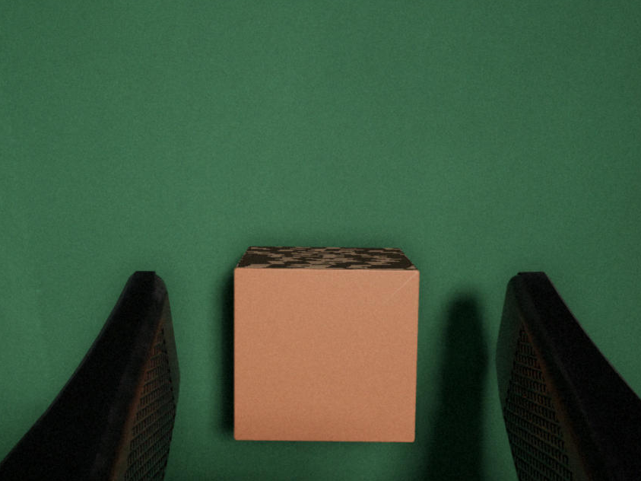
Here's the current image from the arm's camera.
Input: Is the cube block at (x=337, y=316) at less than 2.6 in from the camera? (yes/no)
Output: No
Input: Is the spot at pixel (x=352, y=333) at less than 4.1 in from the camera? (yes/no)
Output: No
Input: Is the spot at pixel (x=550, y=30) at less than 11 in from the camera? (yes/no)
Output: Yes
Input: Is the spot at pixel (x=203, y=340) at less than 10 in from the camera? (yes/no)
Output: Yes
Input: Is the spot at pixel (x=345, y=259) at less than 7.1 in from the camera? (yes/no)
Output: Yes
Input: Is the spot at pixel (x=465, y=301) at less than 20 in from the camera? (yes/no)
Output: Yes
